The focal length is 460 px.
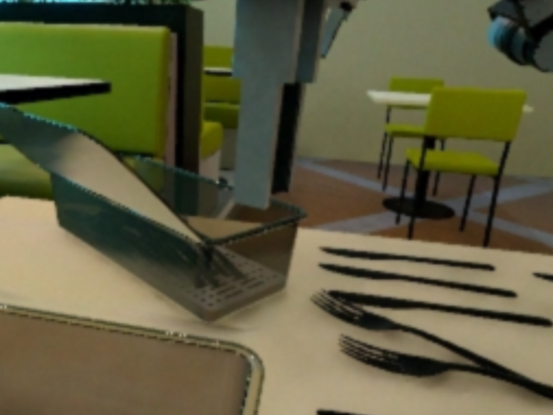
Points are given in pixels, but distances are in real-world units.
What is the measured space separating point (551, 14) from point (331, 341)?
533mm

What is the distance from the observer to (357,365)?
0.964 ft

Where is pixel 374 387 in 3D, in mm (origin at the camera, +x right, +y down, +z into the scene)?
(53, 103, 276)

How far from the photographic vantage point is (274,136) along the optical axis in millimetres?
165

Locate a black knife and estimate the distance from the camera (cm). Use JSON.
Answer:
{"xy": [348, 269], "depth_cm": 42.2}

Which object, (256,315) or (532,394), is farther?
(256,315)

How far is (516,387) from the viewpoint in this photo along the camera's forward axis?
293 mm

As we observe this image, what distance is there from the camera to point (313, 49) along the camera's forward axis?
182mm

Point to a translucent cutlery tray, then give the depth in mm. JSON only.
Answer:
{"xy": [123, 217], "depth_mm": 351}

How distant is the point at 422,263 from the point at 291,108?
31.5 centimetres

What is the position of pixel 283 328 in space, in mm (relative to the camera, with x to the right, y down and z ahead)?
(2, 83, 323)

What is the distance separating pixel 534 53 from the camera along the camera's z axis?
63.8 cm

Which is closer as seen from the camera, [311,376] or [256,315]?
[311,376]

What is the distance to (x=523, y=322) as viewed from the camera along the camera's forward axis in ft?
1.20

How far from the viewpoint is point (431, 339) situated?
31.5cm

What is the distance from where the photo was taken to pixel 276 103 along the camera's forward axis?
0.525 ft

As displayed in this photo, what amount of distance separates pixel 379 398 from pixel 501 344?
11.8cm

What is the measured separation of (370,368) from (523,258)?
277 mm
